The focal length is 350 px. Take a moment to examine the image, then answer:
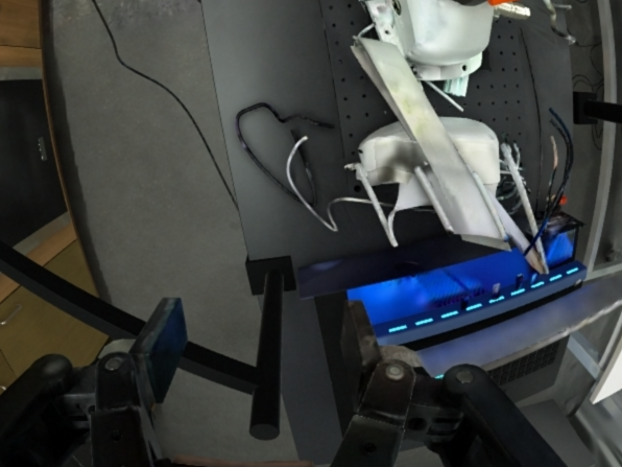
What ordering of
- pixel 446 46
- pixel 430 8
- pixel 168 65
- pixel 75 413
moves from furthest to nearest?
pixel 168 65, pixel 446 46, pixel 430 8, pixel 75 413

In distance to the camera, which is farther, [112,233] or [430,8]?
[112,233]

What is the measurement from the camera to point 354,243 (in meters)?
0.529

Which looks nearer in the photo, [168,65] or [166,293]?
[168,65]

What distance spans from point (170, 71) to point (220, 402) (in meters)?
1.626

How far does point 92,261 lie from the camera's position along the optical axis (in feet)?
4.333

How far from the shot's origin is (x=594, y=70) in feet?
3.659

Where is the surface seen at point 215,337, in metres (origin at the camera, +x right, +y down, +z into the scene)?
(-0.434, 0.486, 1.503)

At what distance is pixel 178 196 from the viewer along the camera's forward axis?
123.8 cm

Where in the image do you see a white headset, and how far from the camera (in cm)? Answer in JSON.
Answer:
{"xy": [460, 156], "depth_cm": 36.5}

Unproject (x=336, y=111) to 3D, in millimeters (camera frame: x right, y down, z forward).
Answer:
(36, -166, 451)

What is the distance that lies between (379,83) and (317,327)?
0.408 m

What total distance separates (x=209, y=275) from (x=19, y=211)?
78.7 cm

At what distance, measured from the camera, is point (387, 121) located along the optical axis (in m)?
0.450

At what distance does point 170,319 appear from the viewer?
0.109 meters

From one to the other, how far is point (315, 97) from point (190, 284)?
1.149 meters

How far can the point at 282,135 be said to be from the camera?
1.506 ft

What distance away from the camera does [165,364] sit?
101 millimetres
